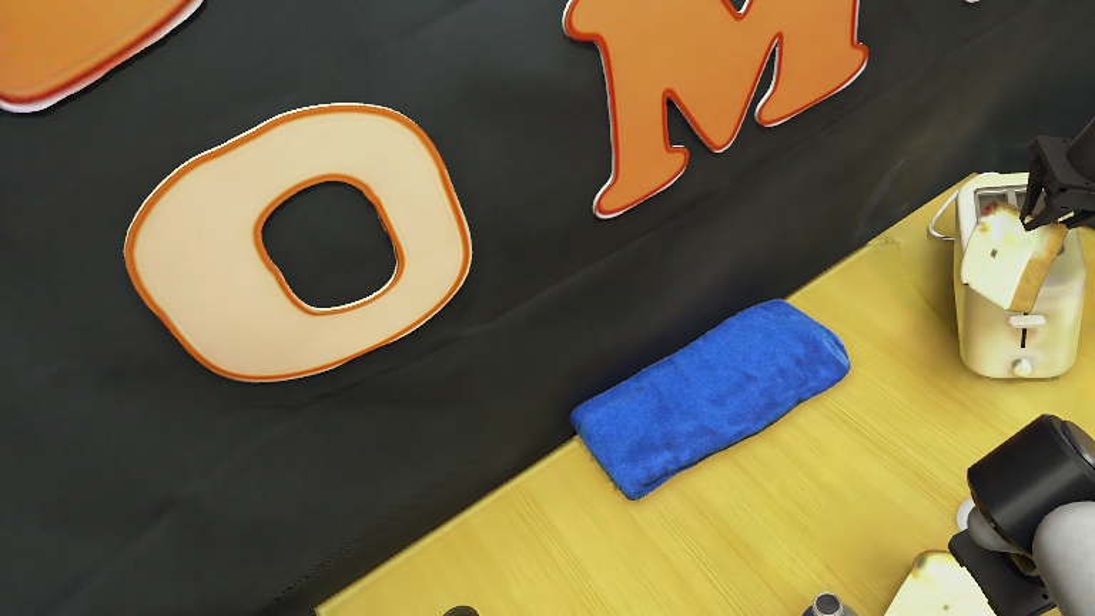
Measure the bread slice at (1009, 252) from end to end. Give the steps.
Real size ≈ 8.6 cm
Endpoints: (988, 299), (1022, 225)
Apparent size = sqrt((1022 - 988)^2 + (299 - 225)^2) = 81 px
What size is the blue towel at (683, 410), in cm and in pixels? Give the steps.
Real size ≈ 37.7 cm
Endpoints: (596, 461), (825, 328)
Apparent size = sqrt((825 - 596)^2 + (461 - 328)^2) = 265 px
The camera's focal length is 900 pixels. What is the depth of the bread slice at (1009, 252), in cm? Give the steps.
Distance from the camera = focal length * real size / apparent size = 900 * 8.6 / 81 = 95.6 cm
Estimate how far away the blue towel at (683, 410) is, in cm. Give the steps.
Distance from the camera = focal length * real size / apparent size = 900 * 37.7 / 265 = 128.0 cm
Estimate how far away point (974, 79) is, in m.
1.264
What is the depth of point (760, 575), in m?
1.074
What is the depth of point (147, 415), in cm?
90.5
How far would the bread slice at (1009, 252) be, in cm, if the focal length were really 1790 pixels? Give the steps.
Distance from the camera = focal length * real size / apparent size = 1790 * 8.6 / 81 = 190.0 cm
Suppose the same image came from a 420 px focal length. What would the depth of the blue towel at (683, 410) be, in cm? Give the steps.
Distance from the camera = focal length * real size / apparent size = 420 * 37.7 / 265 = 59.8 cm
